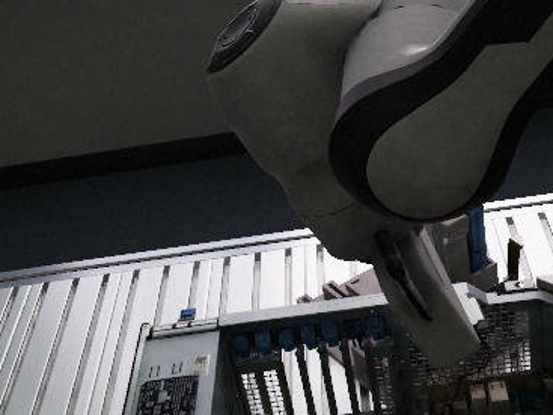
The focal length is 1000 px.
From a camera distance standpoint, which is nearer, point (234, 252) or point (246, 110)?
point (246, 110)

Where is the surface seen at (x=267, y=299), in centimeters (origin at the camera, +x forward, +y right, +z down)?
(119.9, -1.1, 11.0)

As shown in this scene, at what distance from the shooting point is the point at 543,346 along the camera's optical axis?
0.91 m

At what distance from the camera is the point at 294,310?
2.914 ft

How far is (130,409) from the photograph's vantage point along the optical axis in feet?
2.69

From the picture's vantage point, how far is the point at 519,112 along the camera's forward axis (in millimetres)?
523

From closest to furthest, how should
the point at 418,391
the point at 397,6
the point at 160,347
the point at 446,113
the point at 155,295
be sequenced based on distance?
the point at 446,113, the point at 397,6, the point at 160,347, the point at 418,391, the point at 155,295

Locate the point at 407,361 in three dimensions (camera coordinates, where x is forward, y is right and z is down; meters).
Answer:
(0.928, 0.122, 0.143)

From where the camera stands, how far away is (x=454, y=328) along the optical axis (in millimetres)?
653

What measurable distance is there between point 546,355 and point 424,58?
0.47m

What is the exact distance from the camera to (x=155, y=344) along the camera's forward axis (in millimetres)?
889

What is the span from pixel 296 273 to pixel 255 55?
0.65 metres

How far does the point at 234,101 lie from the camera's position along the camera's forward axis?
0.63 metres

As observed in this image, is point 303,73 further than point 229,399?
No

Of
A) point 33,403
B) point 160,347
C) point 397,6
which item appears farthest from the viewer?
point 33,403

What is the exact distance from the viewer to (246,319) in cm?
88.9

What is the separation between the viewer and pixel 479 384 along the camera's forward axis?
93.9 centimetres

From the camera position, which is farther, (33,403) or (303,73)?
(33,403)

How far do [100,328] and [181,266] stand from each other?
138 millimetres

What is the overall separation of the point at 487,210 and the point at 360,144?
772mm

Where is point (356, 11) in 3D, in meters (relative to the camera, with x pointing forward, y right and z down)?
(0.611, 0.049, -0.120)

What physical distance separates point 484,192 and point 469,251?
543mm

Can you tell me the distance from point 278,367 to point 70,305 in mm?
459
